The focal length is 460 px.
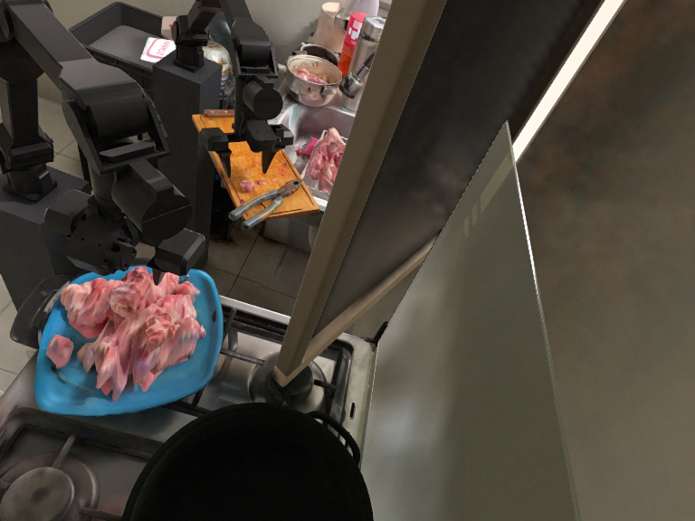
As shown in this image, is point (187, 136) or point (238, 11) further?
point (187, 136)

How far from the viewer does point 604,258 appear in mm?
440

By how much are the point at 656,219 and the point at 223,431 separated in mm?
534

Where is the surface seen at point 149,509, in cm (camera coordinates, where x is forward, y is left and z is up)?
(54.1, 23.2, -29.3)

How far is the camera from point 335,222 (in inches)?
14.68

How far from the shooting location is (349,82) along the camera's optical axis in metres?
1.042

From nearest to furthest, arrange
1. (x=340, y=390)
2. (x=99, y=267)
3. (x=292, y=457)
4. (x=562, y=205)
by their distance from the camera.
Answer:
(x=99, y=267), (x=562, y=205), (x=292, y=457), (x=340, y=390)

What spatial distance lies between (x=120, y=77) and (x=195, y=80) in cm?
88.1

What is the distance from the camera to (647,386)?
0.341 meters

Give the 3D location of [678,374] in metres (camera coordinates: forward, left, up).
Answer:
(0.318, -0.228, -0.079)

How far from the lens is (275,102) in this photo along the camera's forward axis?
32.68 inches

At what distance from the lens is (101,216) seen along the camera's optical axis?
20.88 inches

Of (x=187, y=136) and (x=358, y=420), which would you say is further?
(x=187, y=136)

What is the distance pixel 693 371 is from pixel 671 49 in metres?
0.318

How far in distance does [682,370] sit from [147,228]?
1.540ft

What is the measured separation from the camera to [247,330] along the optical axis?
0.803m

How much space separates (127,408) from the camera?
1.975ft
